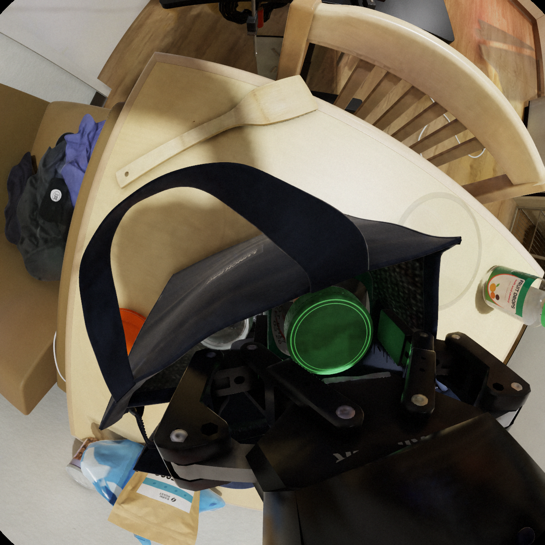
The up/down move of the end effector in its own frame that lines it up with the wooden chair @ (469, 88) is 0.261 metres up.
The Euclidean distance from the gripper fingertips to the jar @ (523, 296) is 0.358 metres.
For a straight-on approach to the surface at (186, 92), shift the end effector 0.157 metres to the left and 0.251 metres up.
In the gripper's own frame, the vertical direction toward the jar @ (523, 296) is down.
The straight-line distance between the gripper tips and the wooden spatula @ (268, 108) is 0.282 metres.
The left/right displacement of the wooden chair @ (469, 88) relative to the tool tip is 0.231 metres to the right.
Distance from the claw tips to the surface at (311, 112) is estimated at 0.286 metres.
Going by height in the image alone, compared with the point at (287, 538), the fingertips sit higher.
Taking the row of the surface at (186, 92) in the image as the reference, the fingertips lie below it.
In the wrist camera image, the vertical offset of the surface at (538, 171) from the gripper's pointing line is 0.168 metres up.
